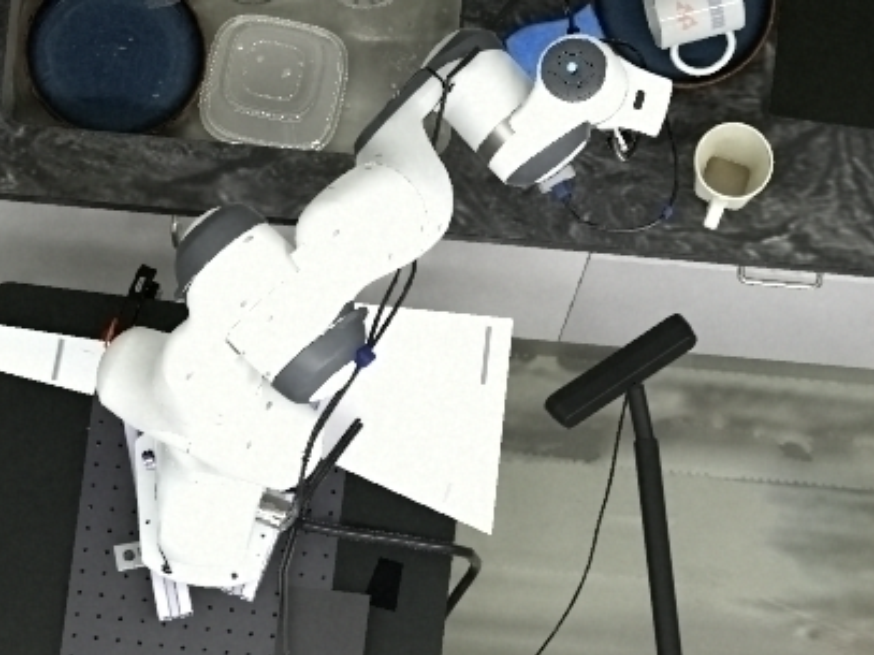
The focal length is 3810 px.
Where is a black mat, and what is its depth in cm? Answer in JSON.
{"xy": [836, 78], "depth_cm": 450.5}
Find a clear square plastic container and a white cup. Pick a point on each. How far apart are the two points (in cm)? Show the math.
Clear square plastic container: pixel (269, 86), depth ≈ 452.9 cm
White cup: pixel (690, 24), depth ≈ 442.2 cm
Offset in the image plane ≈ 50.3 cm
Depth offset = 452.9 - 442.2 = 10.7 cm
Straight-line distance = sqrt(offset in the image plane^2 + depth offset^2) = sqrt(50.3^2 + 10.7^2) = 51.4 cm
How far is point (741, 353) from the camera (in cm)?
519.9
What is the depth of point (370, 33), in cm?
461.1
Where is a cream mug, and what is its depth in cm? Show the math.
Location: (722, 162)
Edge pixels: (695, 192), (764, 136)
Apparent size = sqrt((764 - 695)^2 + (192 - 136)^2) = 89 px
True size ≈ 10.8 cm
Depth = focal length * true size / apparent size = 3810 * 10.8 / 89 = 462.3 cm
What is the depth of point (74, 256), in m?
4.870
